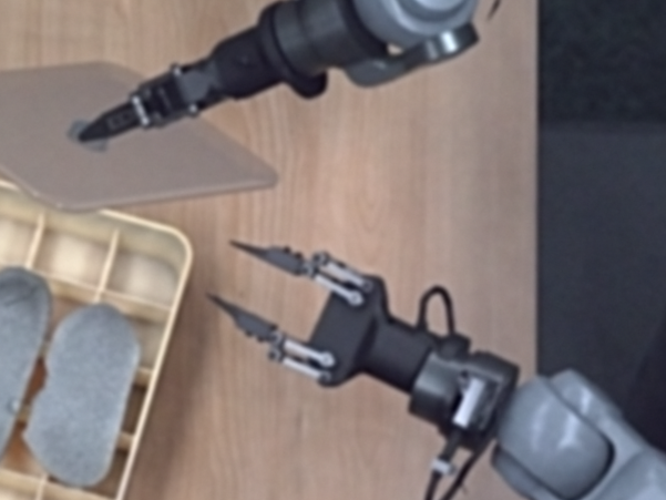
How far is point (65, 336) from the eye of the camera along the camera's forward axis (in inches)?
181.62

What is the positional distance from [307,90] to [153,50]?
1.467 feet

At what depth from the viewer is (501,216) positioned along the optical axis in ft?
15.494

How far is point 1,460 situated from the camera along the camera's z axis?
182.29 inches

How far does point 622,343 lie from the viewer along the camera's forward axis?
508.6 cm

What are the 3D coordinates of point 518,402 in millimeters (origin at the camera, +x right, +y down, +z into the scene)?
(139, 115, 4249)

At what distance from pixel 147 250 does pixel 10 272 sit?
13.1cm

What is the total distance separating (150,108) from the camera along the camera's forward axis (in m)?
4.419

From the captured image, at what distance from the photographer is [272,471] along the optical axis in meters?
4.645

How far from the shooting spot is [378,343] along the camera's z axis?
4290 millimetres

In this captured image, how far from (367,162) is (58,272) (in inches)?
10.90

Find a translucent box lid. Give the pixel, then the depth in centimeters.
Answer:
[167,161], 445.5 centimeters

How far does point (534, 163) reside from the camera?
15.546 ft

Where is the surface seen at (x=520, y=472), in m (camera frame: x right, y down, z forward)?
(0.141, 0.168, 4.247)
